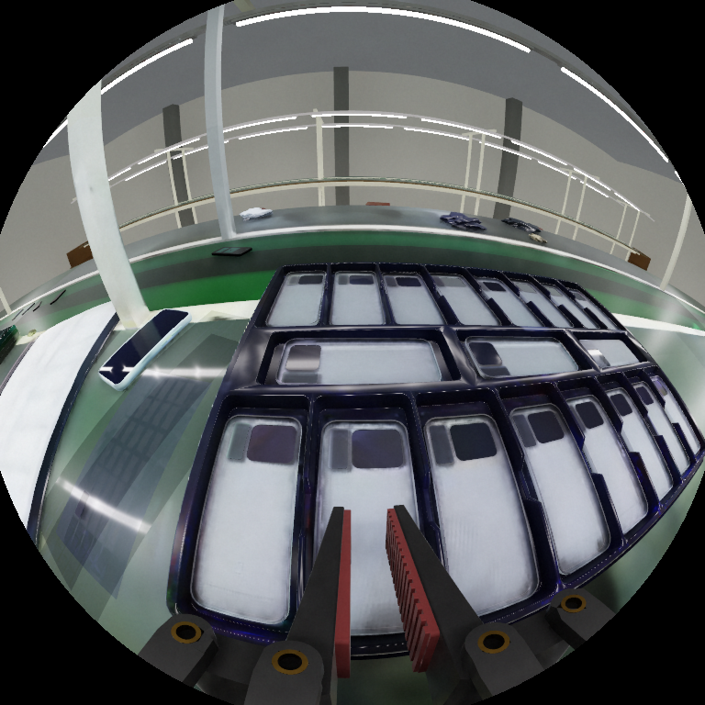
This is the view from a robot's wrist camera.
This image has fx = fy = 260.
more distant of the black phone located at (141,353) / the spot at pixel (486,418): The black phone located at (141,353).
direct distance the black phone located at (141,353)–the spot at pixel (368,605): 35.3 cm.
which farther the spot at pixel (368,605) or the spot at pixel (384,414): The spot at pixel (384,414).
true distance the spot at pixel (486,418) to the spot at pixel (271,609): 18.1 cm.
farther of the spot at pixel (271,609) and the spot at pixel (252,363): The spot at pixel (252,363).
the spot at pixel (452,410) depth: 17.3 cm.
